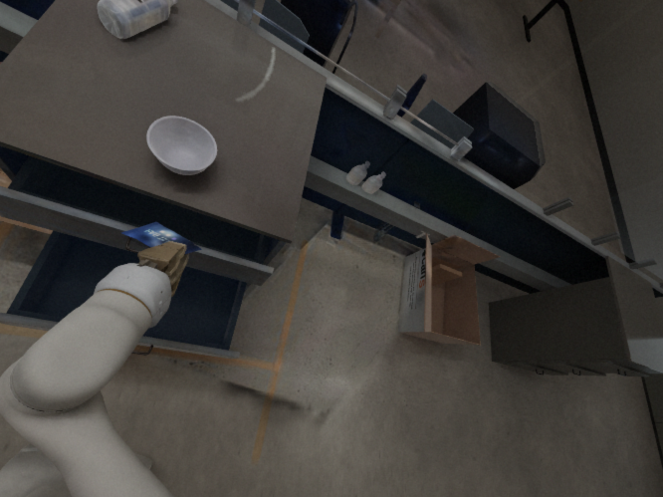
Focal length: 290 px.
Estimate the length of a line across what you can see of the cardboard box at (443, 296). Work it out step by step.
Physical size ≈ 66.6 cm
Endpoints: (434, 340), (457, 236)
Size in pixels = √((457 - 434)² + (340 - 236)²) = 107 px
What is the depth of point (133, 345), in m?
0.356
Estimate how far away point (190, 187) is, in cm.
67.4
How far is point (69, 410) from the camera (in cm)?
31.4
